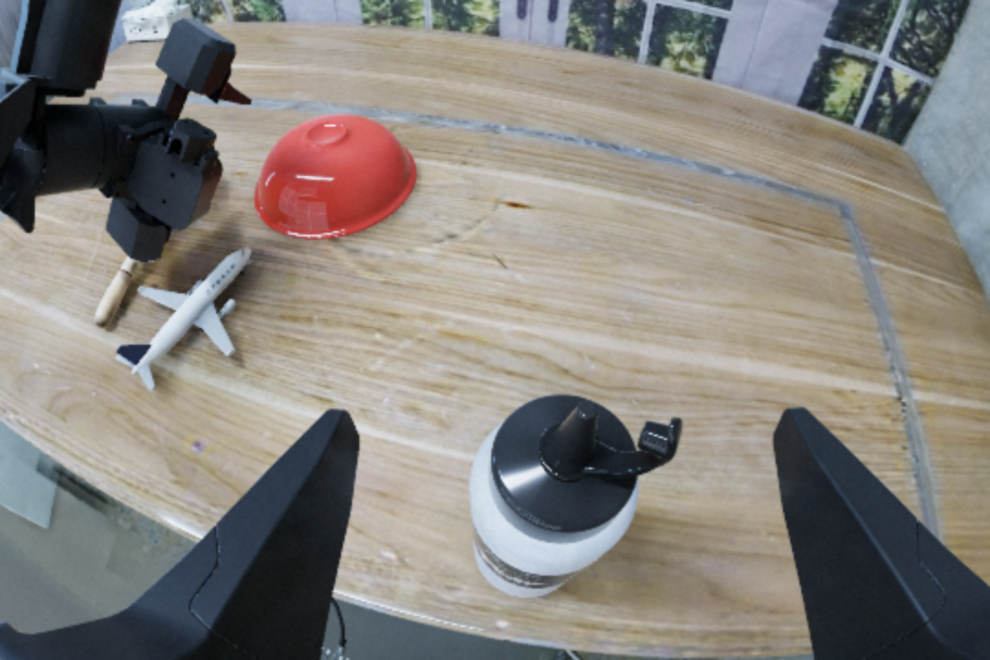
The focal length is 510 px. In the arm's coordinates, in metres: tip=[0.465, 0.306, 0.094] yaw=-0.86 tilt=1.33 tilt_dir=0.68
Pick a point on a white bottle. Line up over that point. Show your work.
White bottle: pixel (525, 556)
Spot straight below the gripper: (537, 509)
Offset right in the picture ≈ -0.001 m
Offset up in the picture ≈ -0.011 m
Picture right, in the arm's axes = (cos(yaw), sin(yaw)) = (cos(-0.86), sin(-0.86)) = (0.652, -0.758)
Picture up, in the arm's axes = (-sin(yaw), cos(yaw)) = (0.758, 0.652)
Move = offset right × picture right + offset up × picture up = -0.001 × (0.652, -0.758) + (-0.011) × (0.758, 0.652) = (-0.009, -0.006) m
Goal = tip + move = (0.465, 0.306) + (-0.009, -0.006) = (0.456, 0.300) m
Length of the move = √((-0.009)² + (-0.006)²) = 0.011 m
Lined up before moving (within 0.02 m)? 0.011 < 0.02, so yes
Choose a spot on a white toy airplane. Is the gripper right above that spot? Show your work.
White toy airplane: pixel (198, 310)
Spot straight below the gripper: (537, 509)
Offset right in the picture ≈ -0.253 m
Offset up in the picture ≈ 0.156 m
Picture right, in the arm's axes = (cos(yaw), sin(yaw)) = (cos(-0.86), sin(-0.86)) = (0.652, -0.758)
Picture up, in the arm's axes = (-sin(yaw), cos(yaw)) = (0.758, 0.652)
Move = offset right × picture right + offset up × picture up = -0.253 × (0.652, -0.758) + 0.156 × (0.758, 0.652) = (-0.047, 0.293) m
Goal = tip + move = (0.465, 0.306) + (-0.047, 0.293) = (0.418, 0.599) m
Length of the move = √((-0.047)² + 0.293²) = 0.297 m
Lined up (within 0.02 m)? 0.297 ≥ 0.02, so no
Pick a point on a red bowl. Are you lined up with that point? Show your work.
Red bowl: pixel (360, 176)
Spot straight below the gripper: (537, 509)
Offset right in the picture ≈ -0.147 m
Offset up in the picture ≈ 0.294 m
Picture right, in the arm's axes = (cos(yaw), sin(yaw)) = (cos(-0.86), sin(-0.86)) = (0.652, -0.758)
Picture up, in the arm's axes = (-sin(yaw), cos(yaw)) = (0.758, 0.652)
Move = offset right × picture right + offset up × picture up = -0.147 × (0.652, -0.758) + 0.294 × (0.758, 0.652) = (0.127, 0.303) m
Goal = tip + move = (0.465, 0.306) + (0.127, 0.303) = (0.592, 0.609) m
Length of the move = √(0.127² + 0.303²) = 0.329 m
Lined up (within 0.02 m)? 0.329 ≥ 0.02, so no
